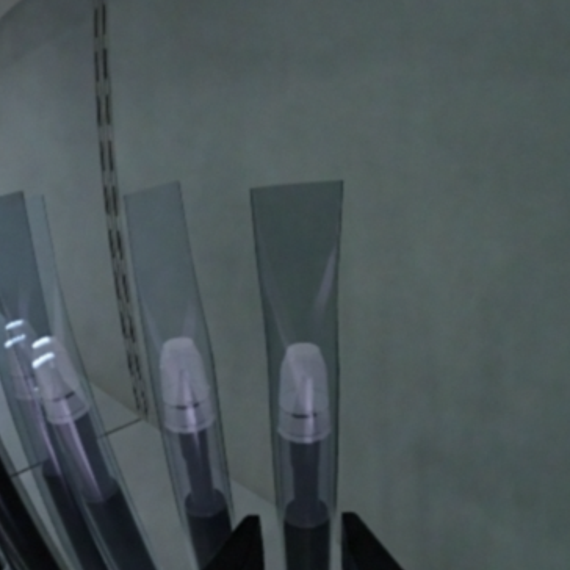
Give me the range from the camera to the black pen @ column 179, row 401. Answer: 83 mm
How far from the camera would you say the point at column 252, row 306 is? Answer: 214 mm
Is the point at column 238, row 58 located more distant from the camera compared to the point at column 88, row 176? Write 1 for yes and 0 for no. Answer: 0
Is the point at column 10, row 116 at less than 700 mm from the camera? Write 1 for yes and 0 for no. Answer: 1
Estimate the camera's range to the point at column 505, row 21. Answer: 116 mm
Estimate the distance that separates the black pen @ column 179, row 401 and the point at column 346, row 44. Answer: 121 mm
